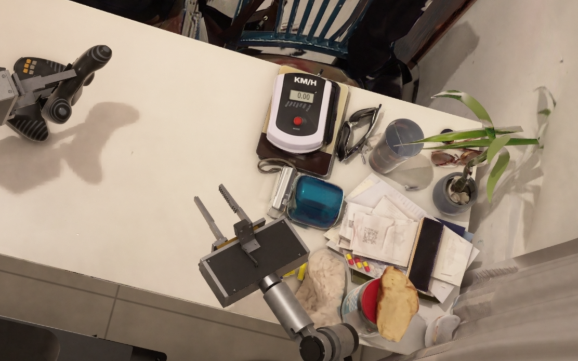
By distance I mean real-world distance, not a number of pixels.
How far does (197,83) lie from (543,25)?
27.51 inches

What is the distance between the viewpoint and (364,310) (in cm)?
137.7

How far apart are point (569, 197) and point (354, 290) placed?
410 mm

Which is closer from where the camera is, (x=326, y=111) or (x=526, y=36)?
(x=326, y=111)

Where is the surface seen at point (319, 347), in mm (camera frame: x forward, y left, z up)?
(1203, -46, -251)

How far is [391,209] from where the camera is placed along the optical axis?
152.2cm

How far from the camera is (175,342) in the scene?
86.48 inches

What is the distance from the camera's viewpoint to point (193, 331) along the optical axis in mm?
2216

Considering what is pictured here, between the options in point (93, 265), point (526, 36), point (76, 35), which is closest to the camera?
point (93, 265)

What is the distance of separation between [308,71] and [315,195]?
22.75 inches

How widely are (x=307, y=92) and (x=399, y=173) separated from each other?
252 millimetres

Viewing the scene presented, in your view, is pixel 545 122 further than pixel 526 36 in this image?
No

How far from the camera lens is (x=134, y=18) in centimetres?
184.6

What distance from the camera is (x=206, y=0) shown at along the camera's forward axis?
8.176 ft

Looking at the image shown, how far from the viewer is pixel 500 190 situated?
5.239ft

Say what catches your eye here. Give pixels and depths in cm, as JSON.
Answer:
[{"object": "receipt", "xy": [378, 243], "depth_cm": 149.2}, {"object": "teal plastic case", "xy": [305, 205], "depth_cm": 149.1}, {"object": "board eraser", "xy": [424, 253], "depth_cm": 149.3}, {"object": "grey pot", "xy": [448, 200], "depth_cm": 154.5}, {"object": "black game controller", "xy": [61, 95], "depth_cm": 126.4}]

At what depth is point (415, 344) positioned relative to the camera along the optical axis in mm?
1516

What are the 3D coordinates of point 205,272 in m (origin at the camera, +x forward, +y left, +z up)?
(1.258, 0.132, -0.145)
